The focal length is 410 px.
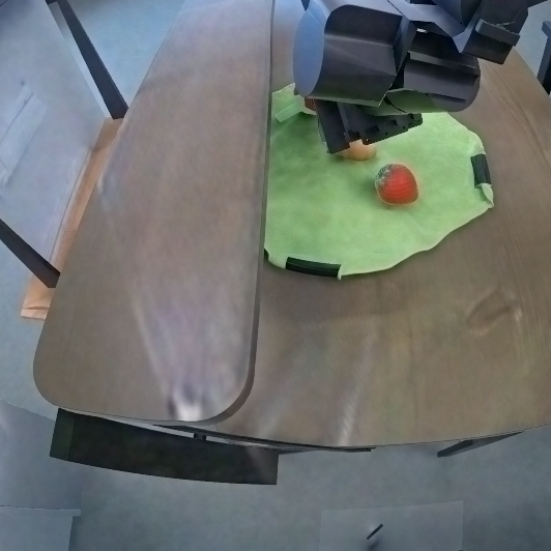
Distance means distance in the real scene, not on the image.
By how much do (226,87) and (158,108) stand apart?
0.06 m

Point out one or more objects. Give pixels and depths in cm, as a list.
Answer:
- red strawberry (395, 180): 35.8 cm

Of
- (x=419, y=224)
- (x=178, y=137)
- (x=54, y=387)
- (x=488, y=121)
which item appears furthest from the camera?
(x=488, y=121)

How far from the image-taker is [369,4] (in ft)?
0.60

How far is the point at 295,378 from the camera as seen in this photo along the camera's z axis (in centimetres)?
32.4

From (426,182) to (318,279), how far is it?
15.9 centimetres

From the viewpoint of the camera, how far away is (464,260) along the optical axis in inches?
13.94

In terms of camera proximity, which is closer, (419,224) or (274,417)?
(274,417)

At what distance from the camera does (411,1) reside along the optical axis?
22.0 centimetres

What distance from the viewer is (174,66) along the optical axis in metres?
0.35

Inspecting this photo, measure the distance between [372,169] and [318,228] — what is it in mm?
96

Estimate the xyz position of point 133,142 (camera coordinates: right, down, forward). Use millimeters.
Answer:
(-115, -107, 301)

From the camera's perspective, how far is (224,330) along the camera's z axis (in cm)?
21.3

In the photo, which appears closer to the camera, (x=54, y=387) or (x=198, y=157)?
(x=54, y=387)

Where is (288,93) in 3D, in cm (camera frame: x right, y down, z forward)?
(2.1, -23.9, 49.9)

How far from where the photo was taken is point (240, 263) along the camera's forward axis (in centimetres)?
23.2

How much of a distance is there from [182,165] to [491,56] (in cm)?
22.0

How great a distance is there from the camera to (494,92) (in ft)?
1.52
